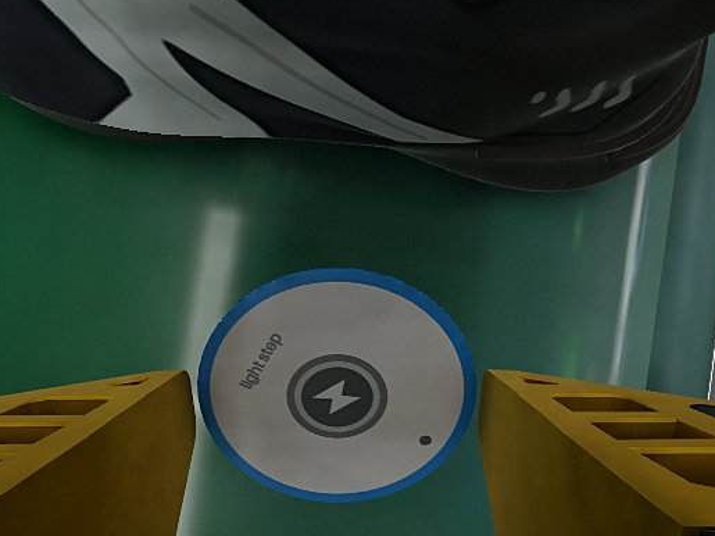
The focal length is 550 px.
(1) Is point column 7, row 370 located more distant from the camera compared to point column 501, row 188? True or false?
Solution: False.
(2) please estimate depth for point column 707, row 435
Give it in centimeters. Round it.
Solution: Roughly 6 cm.
(3) Judging by depth only, is point column 122, row 236 nearer to the viewer than point column 133, row 524? True or false?
Solution: False.
(4) Please report the distance between the lens and point column 256, row 35. Give it in centimeters. Round it.
Solution: Roughly 10 cm.
(5) What is the direct line distance between point column 122, row 236 and point column 7, row 370 in centimeters? Round it.
Solution: Roughly 5 cm.
